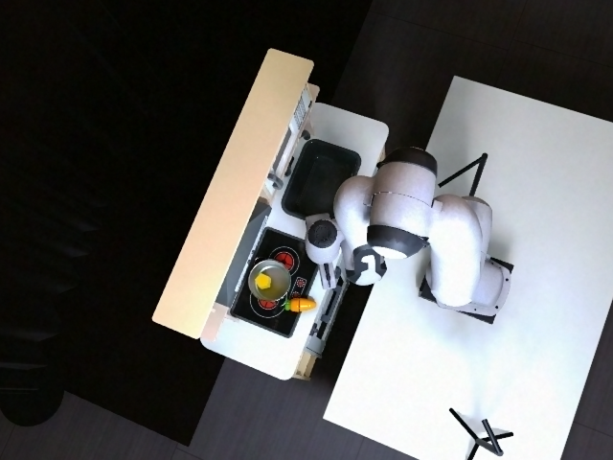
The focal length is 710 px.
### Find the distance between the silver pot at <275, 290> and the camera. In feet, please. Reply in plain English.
It's roughly 6.6ft from the lens.

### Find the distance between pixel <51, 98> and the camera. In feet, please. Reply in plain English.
It's roughly 7.2ft from the lens.

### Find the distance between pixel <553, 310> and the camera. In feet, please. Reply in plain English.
It's roughly 6.7ft from the lens.

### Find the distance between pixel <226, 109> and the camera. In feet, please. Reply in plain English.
It's roughly 9.1ft from the lens.

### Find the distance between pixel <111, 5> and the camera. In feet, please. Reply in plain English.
It's roughly 7.8ft from the lens.

